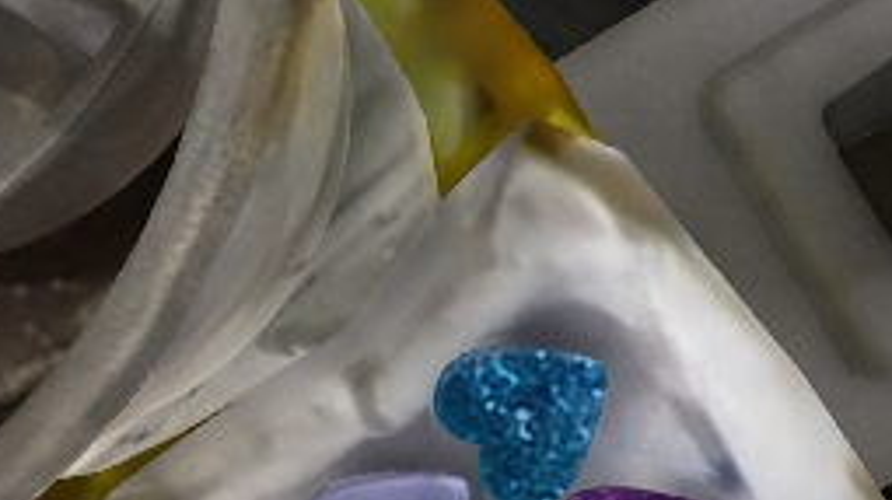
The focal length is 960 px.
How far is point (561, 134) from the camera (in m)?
0.200
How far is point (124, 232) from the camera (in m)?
0.142
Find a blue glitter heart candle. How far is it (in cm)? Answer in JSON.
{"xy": [543, 407], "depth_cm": 21.1}
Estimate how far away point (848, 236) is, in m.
0.823
